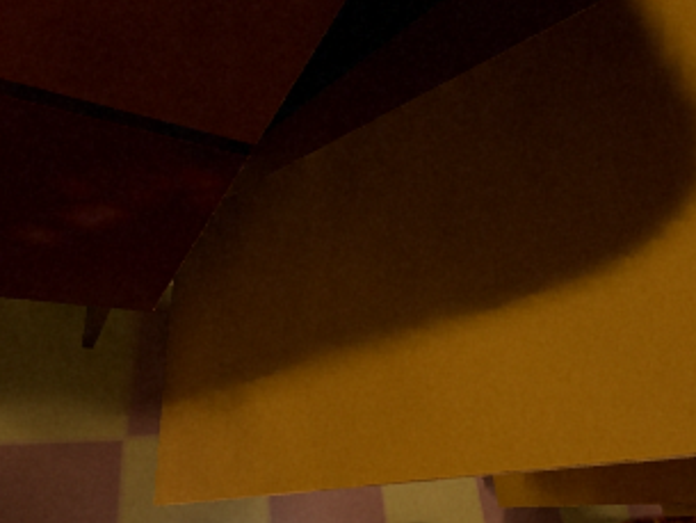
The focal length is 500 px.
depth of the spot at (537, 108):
8.0 in.
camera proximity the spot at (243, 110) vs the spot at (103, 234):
The spot at (243, 110).
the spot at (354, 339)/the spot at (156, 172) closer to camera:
The spot at (156, 172).
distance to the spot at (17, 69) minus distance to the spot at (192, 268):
-23.7 in.
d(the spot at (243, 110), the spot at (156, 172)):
1.2 in.
